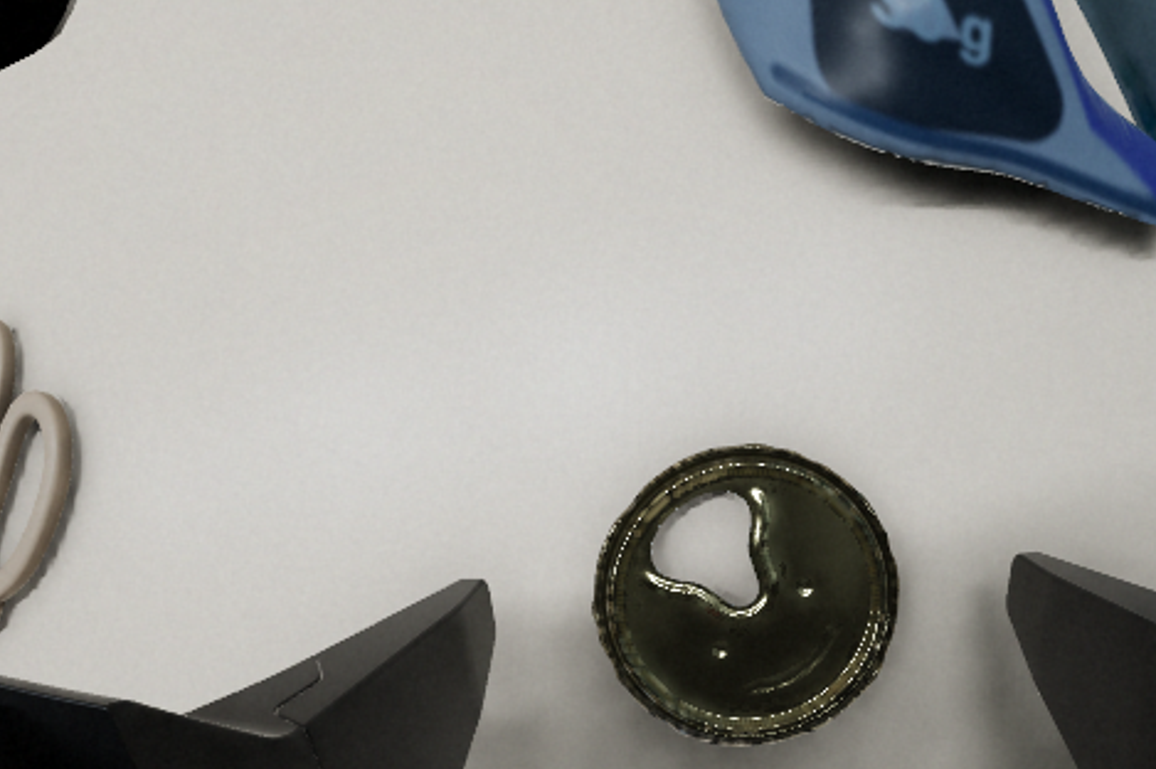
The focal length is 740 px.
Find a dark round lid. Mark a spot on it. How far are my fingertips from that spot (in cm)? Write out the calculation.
Where the fingertips would meet: at (757, 603), depth ≈ 11.2 cm
Dark round lid: at (780, 693), depth ≈ 12.5 cm
Ahead = object depth - fingertip depth = 12.5 - 11.2 = 1.3 cm
Right of the fingertips ≈ 0.6 cm
Down from the fingertips ≈ 1.9 cm
Total distance = sqrt(ahead^2 + right^2 + down^2) = sqrt(1.3^2 + 0.6^2 + 1.9^2) = 2.4 cm
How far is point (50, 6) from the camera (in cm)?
1.0
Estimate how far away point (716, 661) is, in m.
0.126
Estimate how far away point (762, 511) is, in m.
0.127
